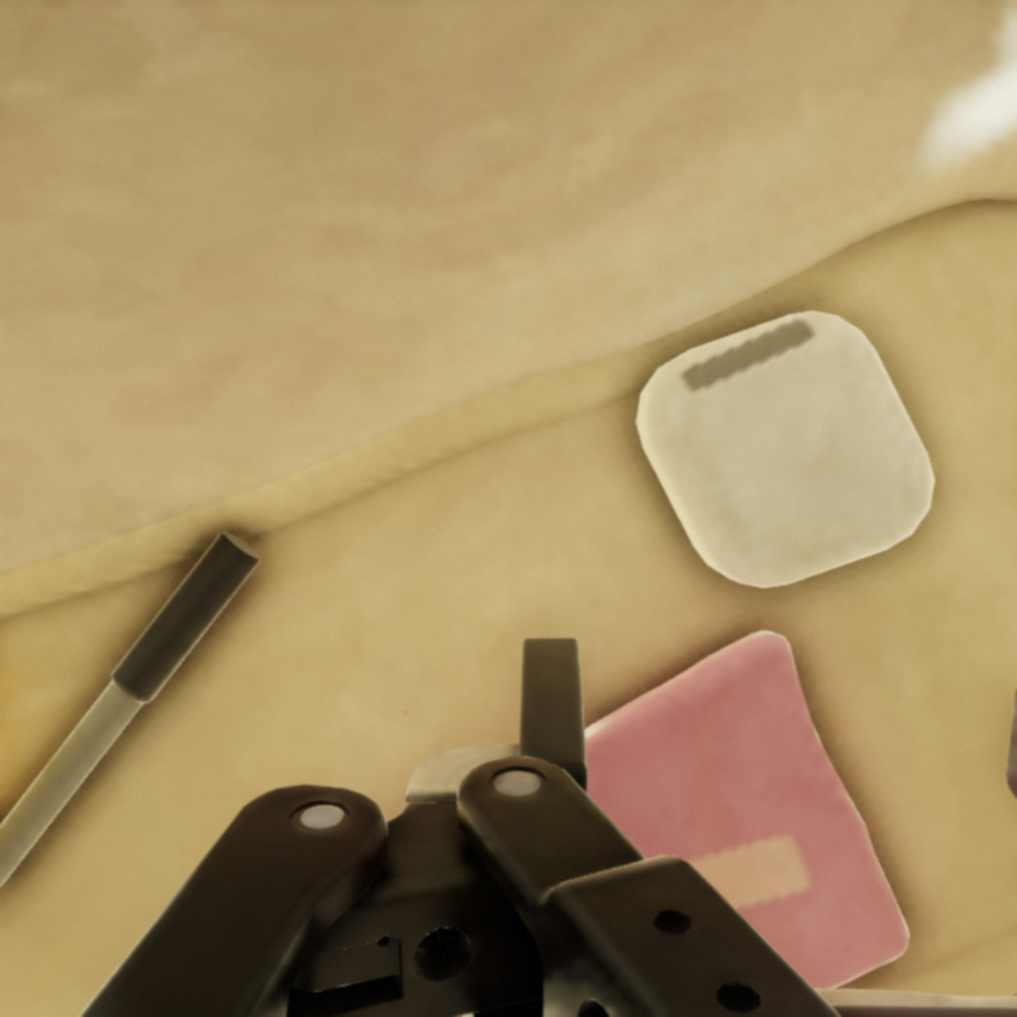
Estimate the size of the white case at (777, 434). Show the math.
Actual size: about 4.0 cm
Opposite edges: (728, 336), (842, 565)
Apparent size = sqrt((842 - 728)^2 + (565 - 336)^2) = 256 px
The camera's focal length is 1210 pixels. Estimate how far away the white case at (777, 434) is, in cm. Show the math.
Depth = focal length * actual size / apparent size = 1210 * 4.0 / 256 = 18.9 cm
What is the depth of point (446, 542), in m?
0.208
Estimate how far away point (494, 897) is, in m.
0.114
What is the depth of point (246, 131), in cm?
11.7
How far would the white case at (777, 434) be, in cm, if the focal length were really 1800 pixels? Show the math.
Depth = focal length * actual size / apparent size = 1800 * 4.0 / 256 = 28.1 cm
